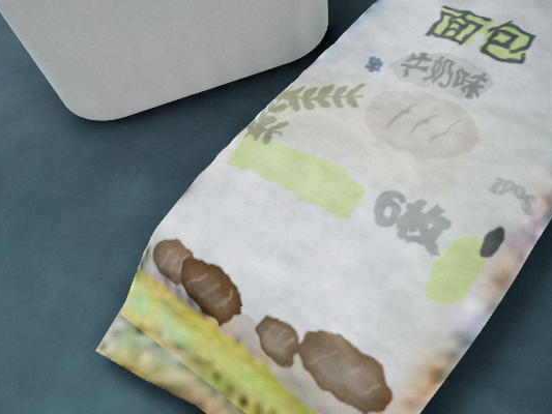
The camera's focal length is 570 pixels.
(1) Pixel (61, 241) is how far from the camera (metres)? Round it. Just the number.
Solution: 0.22
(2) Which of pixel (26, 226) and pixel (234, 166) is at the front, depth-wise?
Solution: pixel (234, 166)
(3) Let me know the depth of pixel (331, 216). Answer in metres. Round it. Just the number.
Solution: 0.16
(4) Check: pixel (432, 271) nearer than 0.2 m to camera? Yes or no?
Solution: yes
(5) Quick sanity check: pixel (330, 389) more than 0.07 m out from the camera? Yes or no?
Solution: yes
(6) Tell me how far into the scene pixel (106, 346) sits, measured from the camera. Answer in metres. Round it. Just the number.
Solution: 0.18
